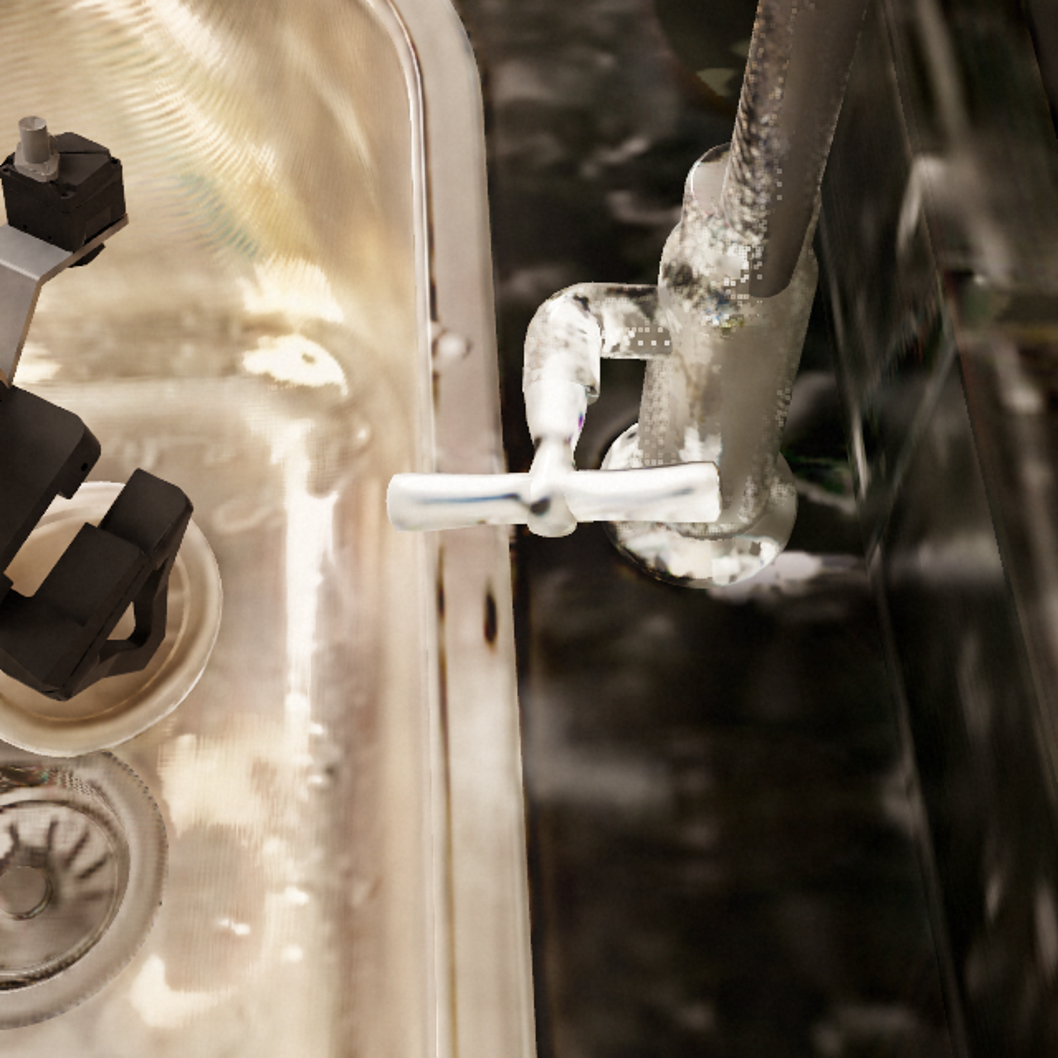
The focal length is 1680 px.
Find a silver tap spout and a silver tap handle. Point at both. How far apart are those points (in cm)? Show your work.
Silver tap spout: pixel (716, 311), depth ≈ 29.0 cm
Silver tap handle: pixel (440, 505), depth ≈ 29.3 cm
Gap across the image ≈ 5.8 cm
Depth gap = 29.3 - 29.0 = 0.3 cm
Total distance = √(gap across the image² + depth gap²) = √(5.8² + 0.3²) = 5.8 cm
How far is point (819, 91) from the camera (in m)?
0.246
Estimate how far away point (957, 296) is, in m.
0.297
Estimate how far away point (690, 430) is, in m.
0.321
